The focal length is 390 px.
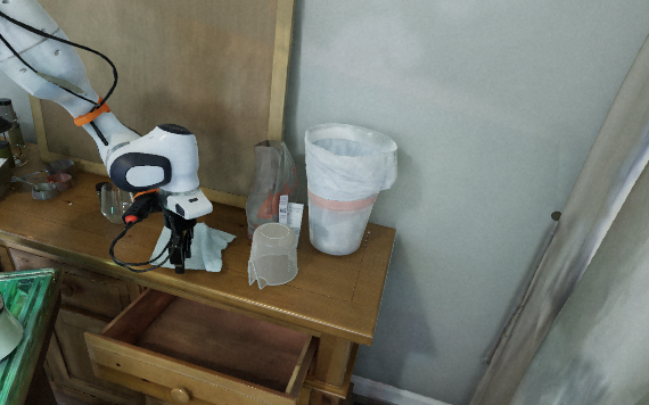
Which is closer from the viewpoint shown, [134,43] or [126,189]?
[126,189]

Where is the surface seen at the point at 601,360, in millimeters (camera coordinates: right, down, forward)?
(578, 330, 795)

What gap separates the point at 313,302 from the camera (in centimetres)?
93.5

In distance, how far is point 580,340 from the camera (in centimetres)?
83.7

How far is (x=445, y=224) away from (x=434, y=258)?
0.138 metres

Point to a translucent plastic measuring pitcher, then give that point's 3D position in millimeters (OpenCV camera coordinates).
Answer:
[282,257], at (-102, 137, 949)

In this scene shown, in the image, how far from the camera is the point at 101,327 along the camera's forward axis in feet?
3.981

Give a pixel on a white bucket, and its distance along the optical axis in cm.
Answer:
(342,241), 108.5 cm

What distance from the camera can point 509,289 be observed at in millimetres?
1291

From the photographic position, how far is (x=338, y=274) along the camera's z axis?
1.039 metres

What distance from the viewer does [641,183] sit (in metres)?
0.696

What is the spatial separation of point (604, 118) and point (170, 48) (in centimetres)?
121.1

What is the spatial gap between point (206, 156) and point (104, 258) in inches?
17.14

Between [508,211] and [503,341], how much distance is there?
50.2 centimetres

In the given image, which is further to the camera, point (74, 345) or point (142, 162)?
point (74, 345)

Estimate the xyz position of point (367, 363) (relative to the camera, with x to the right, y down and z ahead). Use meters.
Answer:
(0.180, 0.683, 1.615)

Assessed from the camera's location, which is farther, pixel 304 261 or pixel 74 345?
pixel 74 345

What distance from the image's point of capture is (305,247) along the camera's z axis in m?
1.135

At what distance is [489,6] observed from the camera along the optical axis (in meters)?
0.973
